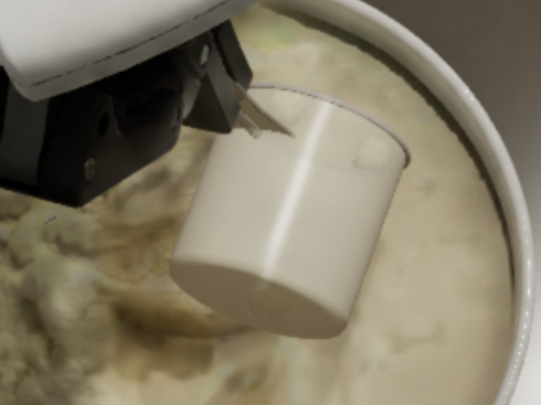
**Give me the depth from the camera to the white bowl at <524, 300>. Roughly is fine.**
About 87 centimetres.

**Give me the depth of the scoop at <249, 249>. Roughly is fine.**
About 82 centimetres.

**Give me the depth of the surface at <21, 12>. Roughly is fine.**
About 60 centimetres.

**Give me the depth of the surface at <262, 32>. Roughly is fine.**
About 90 centimetres.

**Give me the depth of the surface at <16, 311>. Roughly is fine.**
About 88 centimetres.

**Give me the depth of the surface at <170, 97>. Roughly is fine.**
About 76 centimetres.

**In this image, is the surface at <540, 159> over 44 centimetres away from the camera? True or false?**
True.

